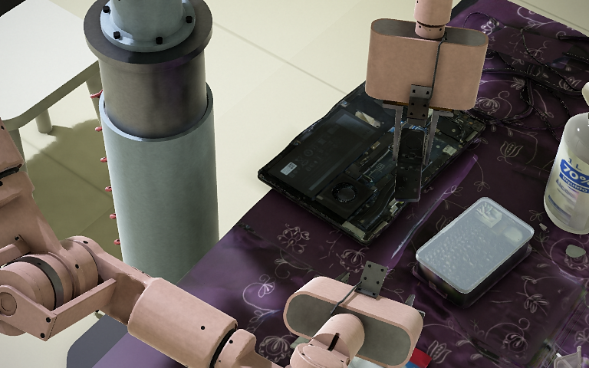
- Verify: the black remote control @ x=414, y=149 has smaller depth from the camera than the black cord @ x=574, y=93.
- Yes.
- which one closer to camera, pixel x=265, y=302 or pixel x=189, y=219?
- Pixel x=265, y=302.
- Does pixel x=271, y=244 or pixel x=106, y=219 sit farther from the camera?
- Pixel x=106, y=219.
